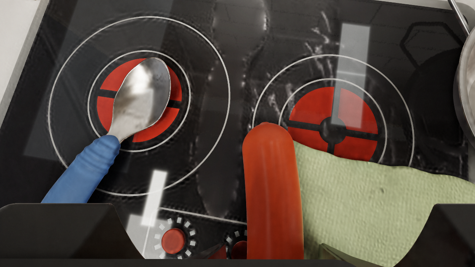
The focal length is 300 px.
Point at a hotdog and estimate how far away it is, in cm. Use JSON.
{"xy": [277, 235], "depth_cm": 13.0}
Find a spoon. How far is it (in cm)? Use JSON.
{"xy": [80, 179], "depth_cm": 15.2}
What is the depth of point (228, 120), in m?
0.173
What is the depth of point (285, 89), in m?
0.177
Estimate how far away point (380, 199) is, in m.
0.157
